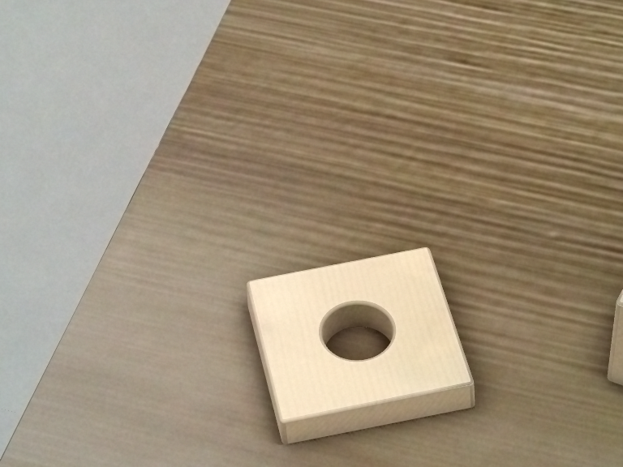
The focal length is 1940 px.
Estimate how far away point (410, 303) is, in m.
0.464
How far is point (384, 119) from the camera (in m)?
0.518
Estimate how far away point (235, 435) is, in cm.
45.3
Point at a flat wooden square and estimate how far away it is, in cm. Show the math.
Pixel: (394, 289)
Endpoints: (262, 363), (454, 325)
Span in pixels = sqrt((454 - 262)^2 + (363 - 325)^2) = 196 px
Actual span ≈ 4.7 cm
Distance from the camera = focal length * actual span / span in pixels = 1940 * 4.7 / 196 = 46.5 cm
